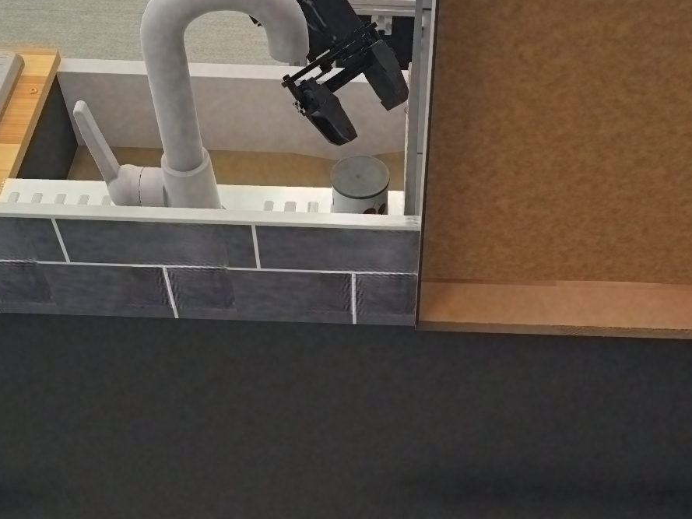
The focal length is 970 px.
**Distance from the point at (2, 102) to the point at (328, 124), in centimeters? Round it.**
29 centimetres

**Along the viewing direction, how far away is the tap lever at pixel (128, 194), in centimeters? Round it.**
71 centimetres

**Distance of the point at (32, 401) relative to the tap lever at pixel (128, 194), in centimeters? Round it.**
23 centimetres

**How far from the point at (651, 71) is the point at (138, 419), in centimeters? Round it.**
52 centimetres

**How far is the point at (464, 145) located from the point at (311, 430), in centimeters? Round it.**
34 centimetres

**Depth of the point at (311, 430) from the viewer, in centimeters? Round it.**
84 centimetres

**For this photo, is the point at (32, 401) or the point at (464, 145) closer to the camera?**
the point at (464, 145)

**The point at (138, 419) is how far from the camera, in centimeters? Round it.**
84 centimetres

